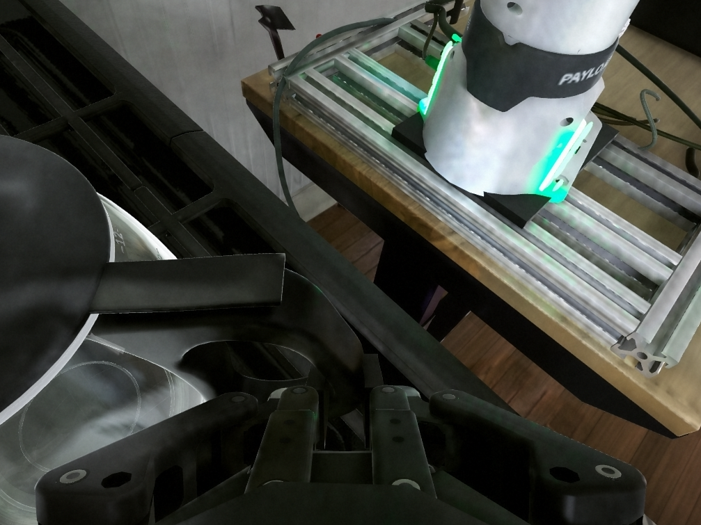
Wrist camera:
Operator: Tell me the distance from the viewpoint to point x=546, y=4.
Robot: About 0.299 metres.
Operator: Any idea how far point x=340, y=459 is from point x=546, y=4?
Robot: About 0.326 metres.
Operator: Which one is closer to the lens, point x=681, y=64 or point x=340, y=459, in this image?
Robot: Point x=340, y=459.
